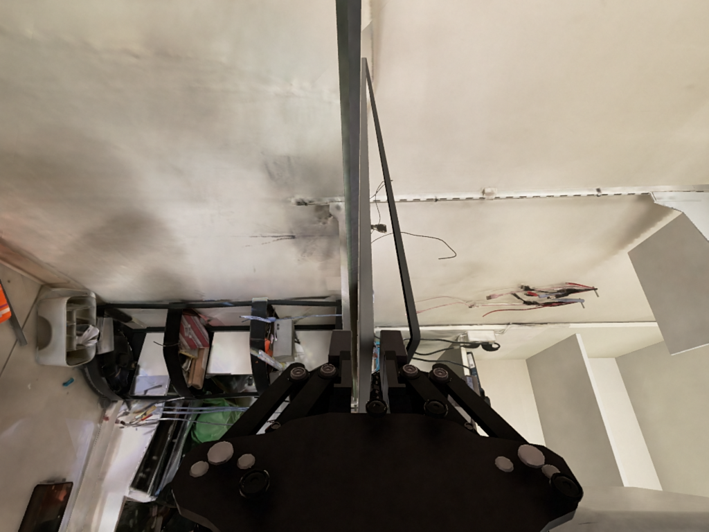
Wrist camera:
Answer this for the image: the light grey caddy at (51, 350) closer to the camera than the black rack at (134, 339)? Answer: Yep.
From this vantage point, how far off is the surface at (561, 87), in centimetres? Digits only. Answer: 47.1
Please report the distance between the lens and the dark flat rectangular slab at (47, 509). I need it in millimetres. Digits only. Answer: 928
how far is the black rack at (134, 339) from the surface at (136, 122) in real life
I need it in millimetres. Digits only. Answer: 1055
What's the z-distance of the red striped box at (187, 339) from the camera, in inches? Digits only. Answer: 43.0
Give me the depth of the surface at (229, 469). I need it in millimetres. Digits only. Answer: 78
